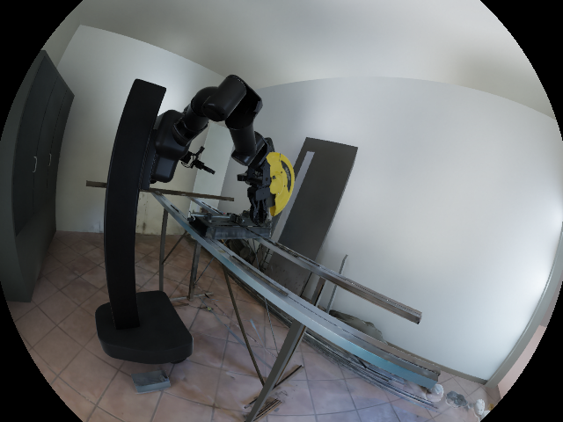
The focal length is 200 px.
Q: Please compute the straight-line distance between pixel (261, 300) and the grey rectangular block at (150, 384).
A: roughly 4.8 ft
Q: how far away is the grey rectangular block at (150, 384) from the camera in this shot
A: roughly 2.0 ft
Q: In terms of distance to the camera, which is greater: pixel (131, 98) or pixel (136, 261)?
A: pixel (136, 261)
